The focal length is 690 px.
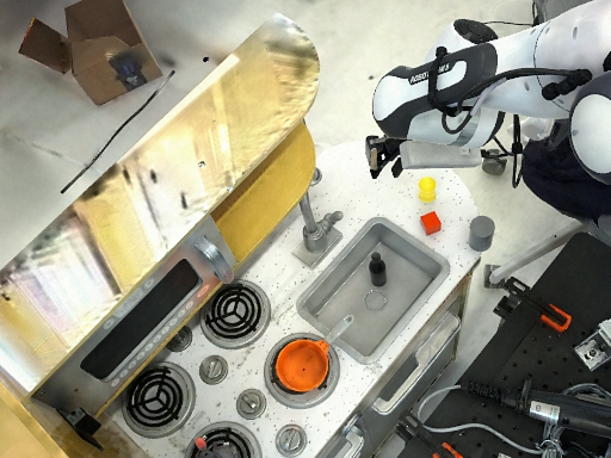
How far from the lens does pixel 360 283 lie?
4.410 feet

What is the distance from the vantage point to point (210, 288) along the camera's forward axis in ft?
3.378

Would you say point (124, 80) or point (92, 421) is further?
point (124, 80)

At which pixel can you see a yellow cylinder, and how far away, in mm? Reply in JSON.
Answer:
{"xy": [425, 190], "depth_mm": 1291}

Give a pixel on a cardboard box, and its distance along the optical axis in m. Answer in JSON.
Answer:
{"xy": [107, 51], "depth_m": 2.152}

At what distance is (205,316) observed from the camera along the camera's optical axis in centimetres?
128.0

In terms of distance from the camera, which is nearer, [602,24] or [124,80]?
[602,24]

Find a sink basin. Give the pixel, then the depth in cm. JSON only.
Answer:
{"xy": [421, 271], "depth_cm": 133.6}

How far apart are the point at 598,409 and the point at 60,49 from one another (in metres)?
1.858

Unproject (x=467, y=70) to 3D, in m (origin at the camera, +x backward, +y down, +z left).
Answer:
(-0.784, -0.180, -0.184)

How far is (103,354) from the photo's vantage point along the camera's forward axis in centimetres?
92.2

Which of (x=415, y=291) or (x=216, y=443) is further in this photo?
(x=415, y=291)

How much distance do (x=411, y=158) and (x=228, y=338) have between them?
0.470 metres

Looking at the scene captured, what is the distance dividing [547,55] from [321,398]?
699 mm

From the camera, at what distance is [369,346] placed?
1284mm

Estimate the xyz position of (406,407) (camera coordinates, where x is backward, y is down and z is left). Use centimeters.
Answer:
(-161.6, 41.8, -23.6)

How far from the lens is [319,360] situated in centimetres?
119.6

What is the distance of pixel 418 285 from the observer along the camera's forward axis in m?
1.325

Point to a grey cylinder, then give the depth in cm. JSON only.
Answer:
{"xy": [481, 240], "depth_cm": 122.2}

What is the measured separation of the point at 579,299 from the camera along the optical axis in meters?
1.056

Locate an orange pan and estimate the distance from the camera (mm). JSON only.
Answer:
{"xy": [303, 376], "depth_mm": 1187}

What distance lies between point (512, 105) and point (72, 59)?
168.8 cm
